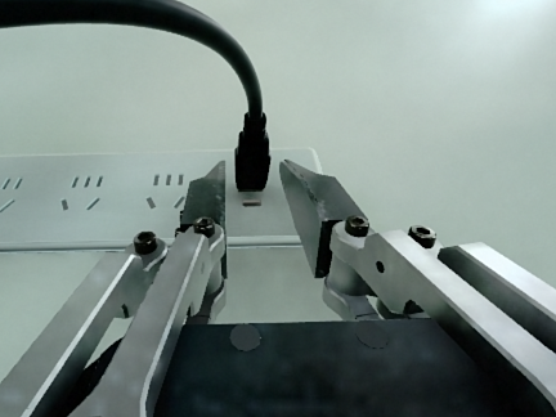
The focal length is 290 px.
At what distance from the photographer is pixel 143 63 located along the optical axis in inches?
8.09

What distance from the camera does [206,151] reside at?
156 millimetres

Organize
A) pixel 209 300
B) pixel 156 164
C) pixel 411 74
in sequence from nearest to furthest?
pixel 209 300 < pixel 156 164 < pixel 411 74

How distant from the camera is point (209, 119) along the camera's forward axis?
177 millimetres

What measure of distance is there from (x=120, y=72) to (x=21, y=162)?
0.103 metres

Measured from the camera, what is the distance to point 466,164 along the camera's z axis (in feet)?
0.587

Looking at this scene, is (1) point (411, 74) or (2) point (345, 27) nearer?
(1) point (411, 74)

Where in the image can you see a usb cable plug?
[250,171]

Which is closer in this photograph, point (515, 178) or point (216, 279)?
point (216, 279)

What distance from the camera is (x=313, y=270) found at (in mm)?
93

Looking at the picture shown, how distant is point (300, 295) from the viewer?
0.406 feet

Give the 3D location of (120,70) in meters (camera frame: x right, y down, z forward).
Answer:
(-0.124, -0.108, 0.198)

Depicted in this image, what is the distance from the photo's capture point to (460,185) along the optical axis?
0.169m

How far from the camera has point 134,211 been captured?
0.421 ft

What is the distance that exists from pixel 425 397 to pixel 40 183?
0.167 m

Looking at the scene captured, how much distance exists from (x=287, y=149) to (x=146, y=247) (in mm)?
116

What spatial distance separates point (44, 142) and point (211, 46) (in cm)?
15.4

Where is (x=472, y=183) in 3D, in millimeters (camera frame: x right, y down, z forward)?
(96, -15, 171)
